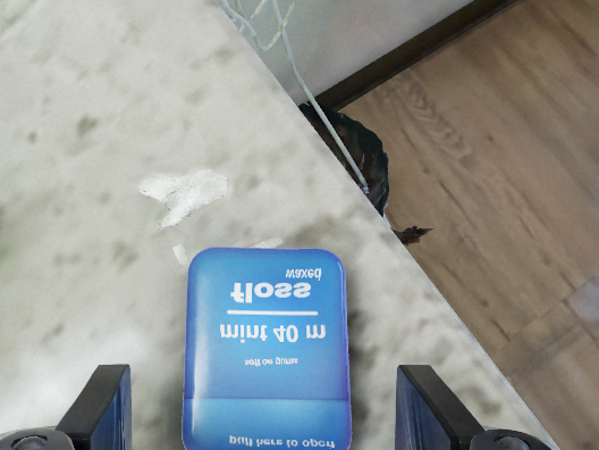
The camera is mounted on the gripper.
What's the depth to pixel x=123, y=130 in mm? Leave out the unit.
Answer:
183
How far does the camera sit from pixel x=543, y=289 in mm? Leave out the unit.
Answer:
1077
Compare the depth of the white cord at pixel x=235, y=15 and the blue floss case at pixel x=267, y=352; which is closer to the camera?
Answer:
blue floss case
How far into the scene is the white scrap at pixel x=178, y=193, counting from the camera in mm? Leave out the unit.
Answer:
176
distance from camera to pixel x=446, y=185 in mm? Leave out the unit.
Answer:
1119
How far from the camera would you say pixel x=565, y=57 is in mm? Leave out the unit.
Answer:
1218
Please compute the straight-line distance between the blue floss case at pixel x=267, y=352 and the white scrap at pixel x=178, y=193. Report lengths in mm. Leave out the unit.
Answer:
54
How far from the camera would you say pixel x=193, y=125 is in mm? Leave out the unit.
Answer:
185
